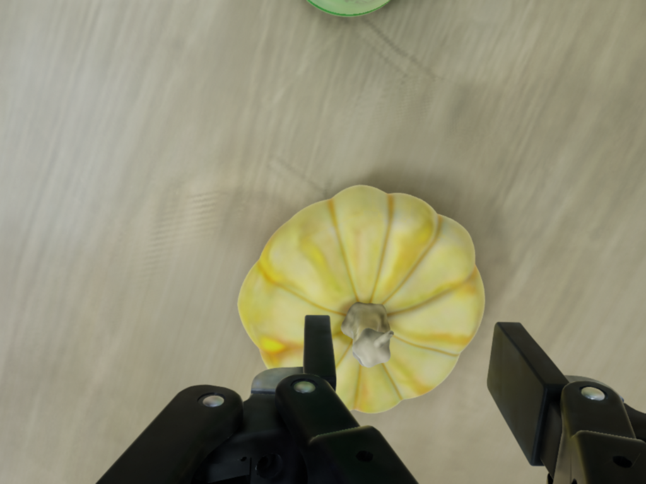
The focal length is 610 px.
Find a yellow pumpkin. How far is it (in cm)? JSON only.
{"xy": [377, 248], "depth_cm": 29.5}
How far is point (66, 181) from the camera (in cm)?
34.9
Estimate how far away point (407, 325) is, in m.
0.304
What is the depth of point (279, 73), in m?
0.332
